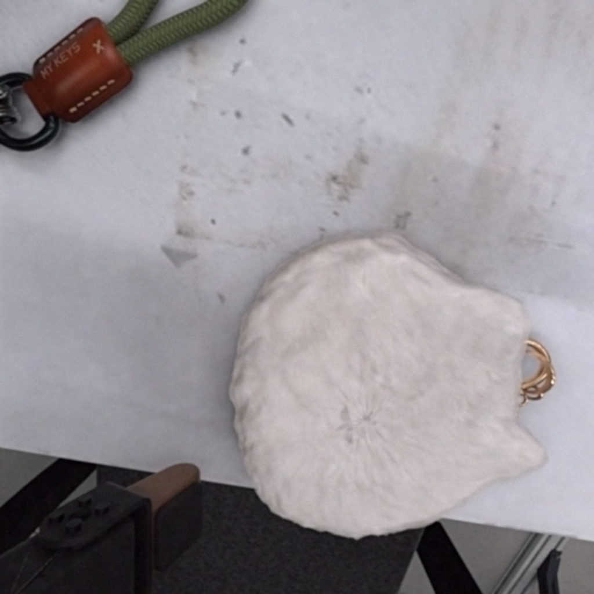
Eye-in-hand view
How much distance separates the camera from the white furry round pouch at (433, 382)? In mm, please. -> The white furry round pouch at (433, 382) sits about 136 millimeters away.
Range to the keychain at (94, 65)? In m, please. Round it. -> The depth is 0.12 meters.
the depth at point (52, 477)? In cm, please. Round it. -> 42 centimeters.
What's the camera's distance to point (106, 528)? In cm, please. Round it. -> It's roughly 10 centimeters from the lens.
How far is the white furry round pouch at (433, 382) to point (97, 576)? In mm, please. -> Roughly 127 millimeters.
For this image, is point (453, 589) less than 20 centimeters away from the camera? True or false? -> False
